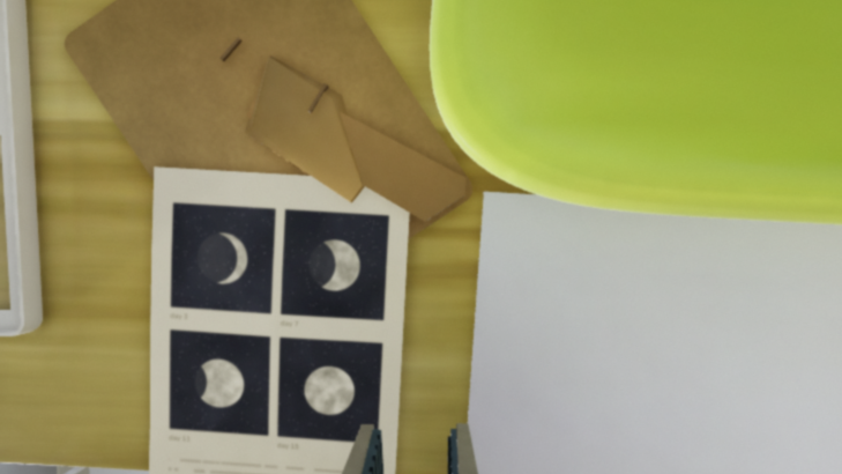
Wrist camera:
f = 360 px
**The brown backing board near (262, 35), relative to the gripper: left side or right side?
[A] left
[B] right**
[A] left

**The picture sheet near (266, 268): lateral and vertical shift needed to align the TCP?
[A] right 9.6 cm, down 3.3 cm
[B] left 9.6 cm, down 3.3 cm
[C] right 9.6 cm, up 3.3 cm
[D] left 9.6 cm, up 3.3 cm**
[D] left 9.6 cm, up 3.3 cm

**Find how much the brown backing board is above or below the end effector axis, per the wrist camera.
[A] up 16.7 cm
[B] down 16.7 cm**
[A] up 16.7 cm

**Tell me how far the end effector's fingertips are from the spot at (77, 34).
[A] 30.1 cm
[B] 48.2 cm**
[A] 30.1 cm

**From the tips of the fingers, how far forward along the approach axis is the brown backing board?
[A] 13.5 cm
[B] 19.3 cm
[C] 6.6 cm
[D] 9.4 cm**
[A] 13.5 cm

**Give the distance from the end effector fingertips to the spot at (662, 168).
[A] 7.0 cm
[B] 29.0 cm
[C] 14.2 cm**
[C] 14.2 cm

